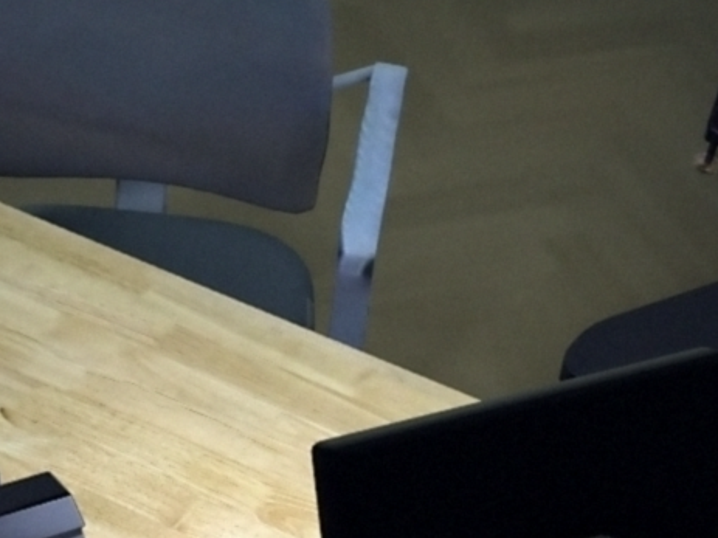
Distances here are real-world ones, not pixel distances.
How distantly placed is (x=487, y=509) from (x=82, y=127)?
1.429 meters

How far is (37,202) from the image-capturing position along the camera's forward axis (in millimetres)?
3287

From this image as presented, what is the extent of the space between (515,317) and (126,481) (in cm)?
147.0

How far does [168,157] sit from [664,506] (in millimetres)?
1386

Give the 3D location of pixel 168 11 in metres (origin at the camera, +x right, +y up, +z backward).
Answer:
(-0.239, 0.324, -2.400)

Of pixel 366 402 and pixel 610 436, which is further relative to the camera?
pixel 366 402

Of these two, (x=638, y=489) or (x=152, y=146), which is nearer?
(x=638, y=489)

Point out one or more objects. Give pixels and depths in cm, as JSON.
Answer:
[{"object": "office chair", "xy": [89, 34], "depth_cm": 240.6}]

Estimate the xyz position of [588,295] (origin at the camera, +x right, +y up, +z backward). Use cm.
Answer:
(39.8, -4.6, -325.3)

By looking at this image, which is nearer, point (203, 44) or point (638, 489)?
point (638, 489)

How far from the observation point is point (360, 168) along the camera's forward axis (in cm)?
231.5

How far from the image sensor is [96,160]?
8.204ft

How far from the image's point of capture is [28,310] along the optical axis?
6.496 ft

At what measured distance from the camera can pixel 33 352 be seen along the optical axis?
6.331ft

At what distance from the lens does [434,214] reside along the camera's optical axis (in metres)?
3.388

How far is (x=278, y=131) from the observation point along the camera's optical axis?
95.99 inches

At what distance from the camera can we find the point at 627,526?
1.205 meters

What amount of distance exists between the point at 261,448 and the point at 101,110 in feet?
2.455
